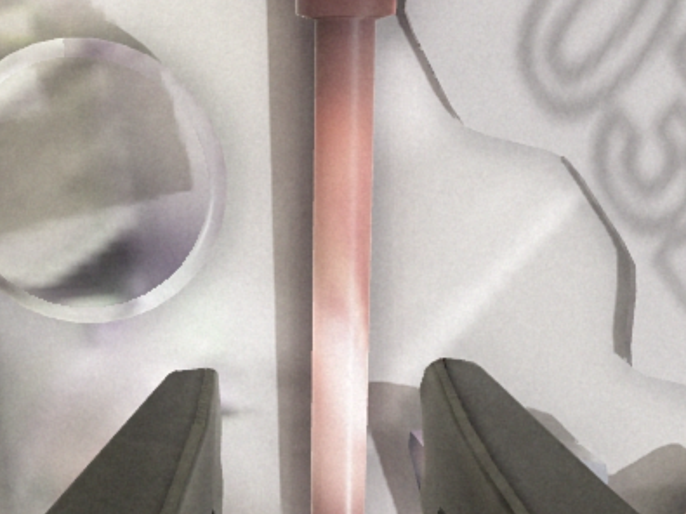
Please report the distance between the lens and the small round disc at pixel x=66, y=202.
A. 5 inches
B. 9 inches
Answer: A. 5 inches
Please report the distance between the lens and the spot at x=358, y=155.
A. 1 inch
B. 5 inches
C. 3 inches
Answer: B. 5 inches
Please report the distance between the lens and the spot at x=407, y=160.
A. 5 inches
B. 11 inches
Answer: A. 5 inches
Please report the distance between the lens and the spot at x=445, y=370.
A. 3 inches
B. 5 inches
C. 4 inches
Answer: C. 4 inches
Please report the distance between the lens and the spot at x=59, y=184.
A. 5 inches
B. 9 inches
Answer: A. 5 inches
